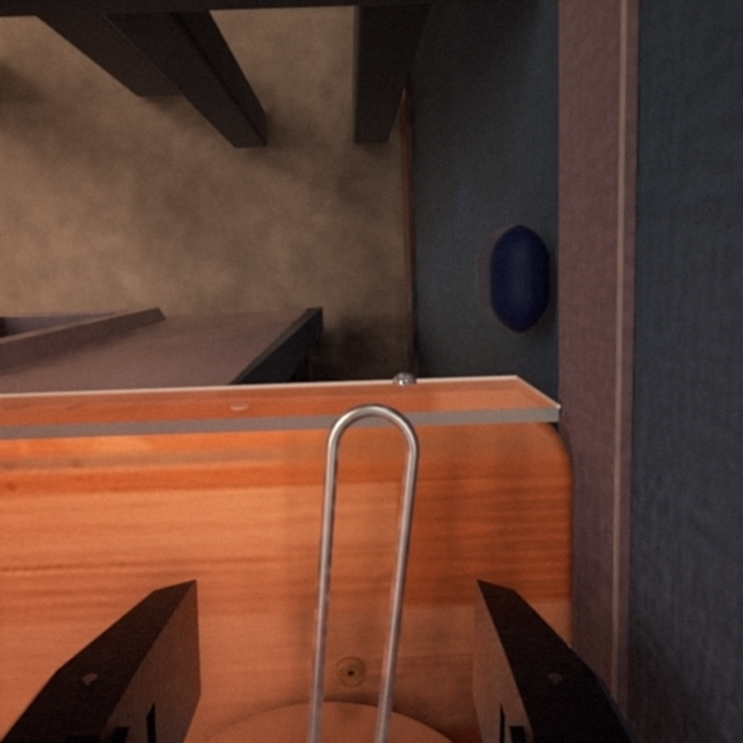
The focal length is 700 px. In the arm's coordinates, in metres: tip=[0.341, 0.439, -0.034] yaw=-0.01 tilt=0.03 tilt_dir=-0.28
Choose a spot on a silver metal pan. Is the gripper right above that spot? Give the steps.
Silver metal pan: pixel (353, 722)
Going straight down, the gripper lands at: (338, 583)
Gap right in the picture ~ 0.003 m
Gap up in the picture ~ -0.027 m
Picture right, in the arm's axes = (cos(yaw), sin(yaw)) = (cos(-0.01), sin(-0.01)) = (1.000, -0.010)
Picture up, in the arm's axes = (-sin(yaw), cos(yaw)) = (0.010, 1.000)
Move = gap right * picture right + gap up * picture up = 0.003 * (1.000, -0.010) + (-0.027) * (0.010, 1.000) = (0.003, -0.027) m
New position = tip + move = (0.341, 0.439) + (0.003, -0.027) = (0.344, 0.412) m
Length of the move = sqrt(0.003**2 + (-0.027)**2) = 0.027 m
Lined up (within 0.02 m)? 0.027 >= 0.02, so no
